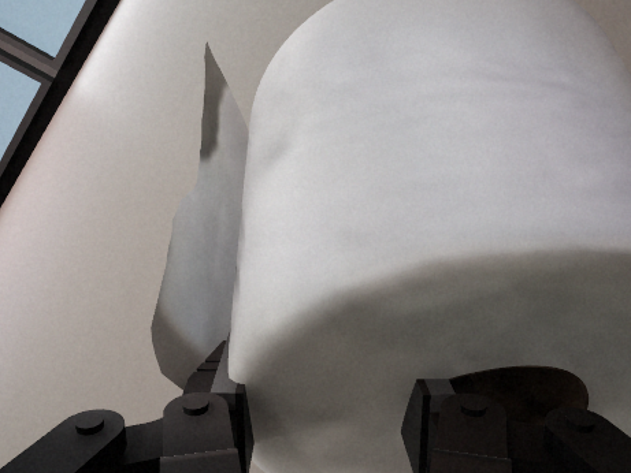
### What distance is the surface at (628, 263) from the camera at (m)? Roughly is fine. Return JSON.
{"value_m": 0.11}

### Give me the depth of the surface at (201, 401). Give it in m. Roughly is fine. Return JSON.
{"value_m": 0.13}

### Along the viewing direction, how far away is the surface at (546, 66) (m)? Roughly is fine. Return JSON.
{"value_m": 0.14}

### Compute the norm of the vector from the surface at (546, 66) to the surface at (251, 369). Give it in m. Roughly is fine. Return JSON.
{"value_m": 0.09}

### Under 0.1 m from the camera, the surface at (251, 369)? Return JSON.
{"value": false}

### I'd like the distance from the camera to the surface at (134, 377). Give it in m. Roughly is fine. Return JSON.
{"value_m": 0.55}

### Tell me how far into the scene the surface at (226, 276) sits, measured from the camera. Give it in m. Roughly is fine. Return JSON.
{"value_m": 0.18}

